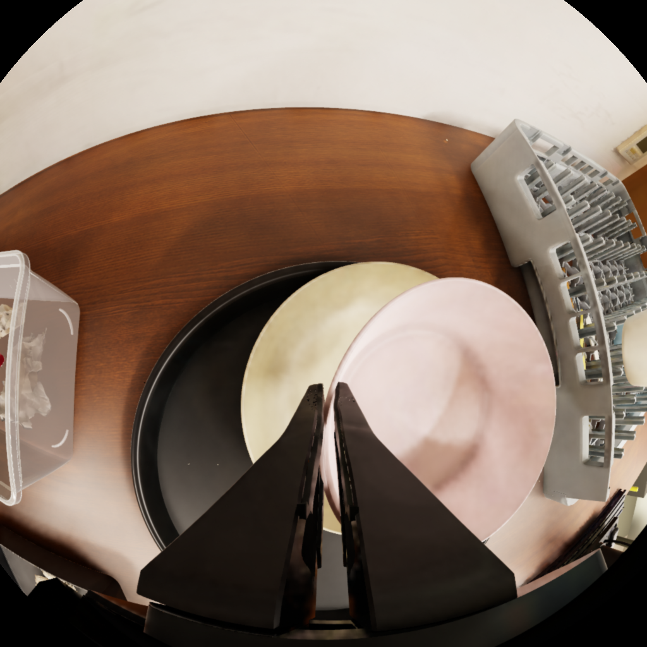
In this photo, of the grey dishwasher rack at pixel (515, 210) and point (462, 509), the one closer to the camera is point (462, 509).
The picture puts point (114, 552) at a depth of one hundred fifty-four millimetres.
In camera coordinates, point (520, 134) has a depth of two hundred ten millimetres.
